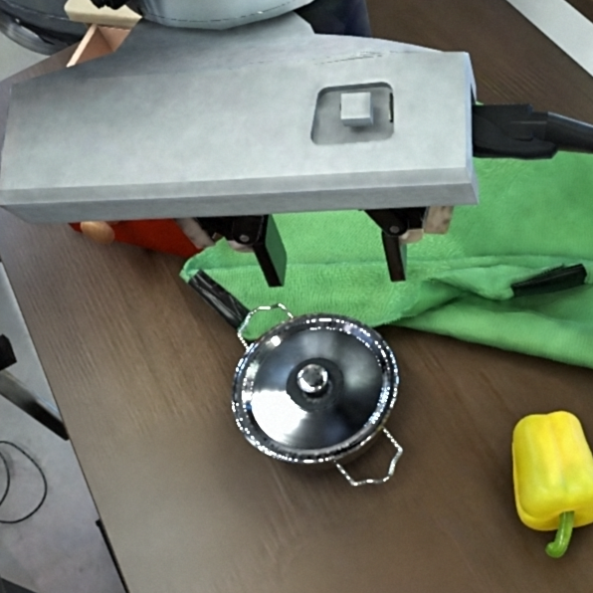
Query: Distance of the silver pot lid located at <330, 400> from the lens? Measure in inches.
Result: 18.8 in.
Query: camera to the yellow bell pepper located at <554, 448> distance pls
Measure in inches.
Result: 16.6 in.
Query: When you look at this photo, can you tell me which of the two, the spot at pixel <75, 523> or the spot at pixel <93, 225>, is positioned farther away from the camera that took it?
Result: The spot at pixel <75, 523>.
Query: So how far away from us is the spot at pixel <196, 309> in this picture? Measure in inches.
Result: 22.7 in.
Query: Would you say the spot at pixel <25, 219> is behind the spot at pixel <457, 572>, depth-wise, from the camera's view? (yes/no)
Result: No.
